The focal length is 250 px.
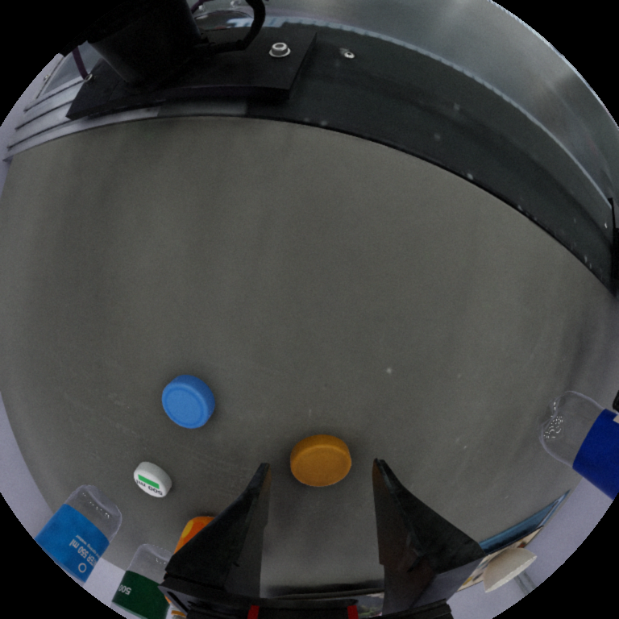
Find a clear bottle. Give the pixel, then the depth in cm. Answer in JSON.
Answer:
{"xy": [104, 499], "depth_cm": 14.0}

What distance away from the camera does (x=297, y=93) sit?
0.115 meters

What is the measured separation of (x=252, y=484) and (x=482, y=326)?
0.168 metres

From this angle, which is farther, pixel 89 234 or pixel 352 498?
pixel 352 498

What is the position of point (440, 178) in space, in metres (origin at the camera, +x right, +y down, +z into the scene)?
(0.084, -0.084, 0.128)

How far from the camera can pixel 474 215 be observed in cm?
13.1

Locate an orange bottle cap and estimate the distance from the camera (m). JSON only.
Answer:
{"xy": [311, 461], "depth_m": 0.134}

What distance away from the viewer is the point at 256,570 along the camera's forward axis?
0.224 ft

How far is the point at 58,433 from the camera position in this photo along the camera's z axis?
0.140 metres

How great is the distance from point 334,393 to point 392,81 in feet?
0.703

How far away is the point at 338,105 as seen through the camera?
0.384ft

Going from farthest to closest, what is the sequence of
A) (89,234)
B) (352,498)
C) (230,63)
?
(352,498), (89,234), (230,63)

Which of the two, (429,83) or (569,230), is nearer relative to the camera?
(429,83)

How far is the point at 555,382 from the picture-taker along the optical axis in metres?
0.154

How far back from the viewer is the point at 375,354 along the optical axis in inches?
5.49

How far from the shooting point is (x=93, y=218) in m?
0.120

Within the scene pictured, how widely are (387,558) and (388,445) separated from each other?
8.4cm

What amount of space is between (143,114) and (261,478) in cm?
24.6

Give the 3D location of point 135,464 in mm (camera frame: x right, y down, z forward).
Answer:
(-148, 132, 145)

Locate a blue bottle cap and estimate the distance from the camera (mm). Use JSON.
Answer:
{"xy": [189, 411], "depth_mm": 126}
